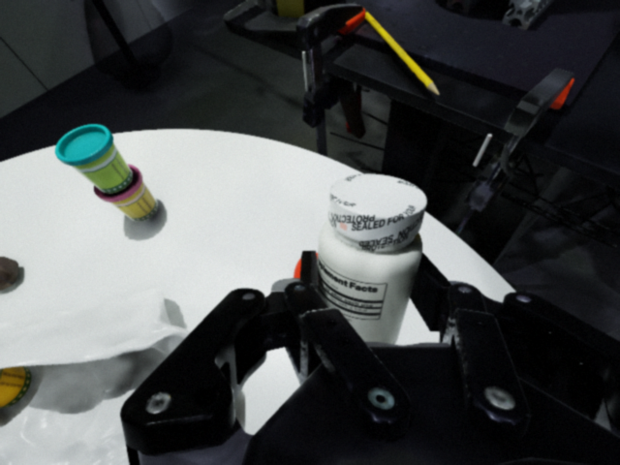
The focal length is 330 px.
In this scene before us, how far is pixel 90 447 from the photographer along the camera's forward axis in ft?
0.872

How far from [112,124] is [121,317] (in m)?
1.671

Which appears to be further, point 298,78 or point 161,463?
point 298,78

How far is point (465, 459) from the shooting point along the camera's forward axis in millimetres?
63

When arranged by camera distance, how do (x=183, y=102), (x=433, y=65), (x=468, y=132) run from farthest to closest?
(x=183, y=102), (x=468, y=132), (x=433, y=65)

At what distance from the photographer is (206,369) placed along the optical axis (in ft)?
0.267

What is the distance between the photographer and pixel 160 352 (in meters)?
0.280

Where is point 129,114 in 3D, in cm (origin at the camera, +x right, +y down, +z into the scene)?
(-91.2, -59.4, 164.4)

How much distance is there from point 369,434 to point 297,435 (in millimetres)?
15

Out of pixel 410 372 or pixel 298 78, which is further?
pixel 298 78

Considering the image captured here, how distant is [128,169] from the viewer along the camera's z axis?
1.133ft

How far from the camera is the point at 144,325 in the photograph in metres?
0.270

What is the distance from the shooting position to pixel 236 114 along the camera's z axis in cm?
156.8

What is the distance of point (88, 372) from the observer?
29.9 centimetres

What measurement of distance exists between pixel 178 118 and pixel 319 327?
1736 millimetres

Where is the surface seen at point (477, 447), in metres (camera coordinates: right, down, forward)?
(0.034, 0.043, 0.066)
